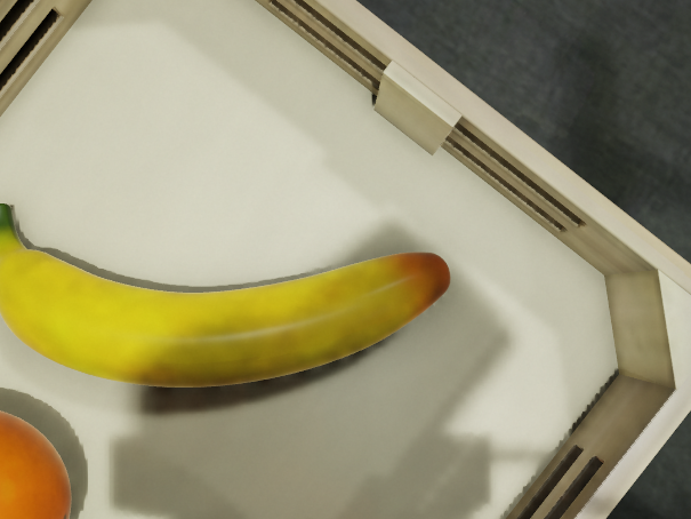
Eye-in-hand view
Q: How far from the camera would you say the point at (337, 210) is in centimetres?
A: Approximately 29.5 centimeters.
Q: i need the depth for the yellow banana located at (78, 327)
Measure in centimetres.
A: Approximately 25.0 centimeters.
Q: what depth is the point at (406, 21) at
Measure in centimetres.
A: Approximately 106.4 centimeters.
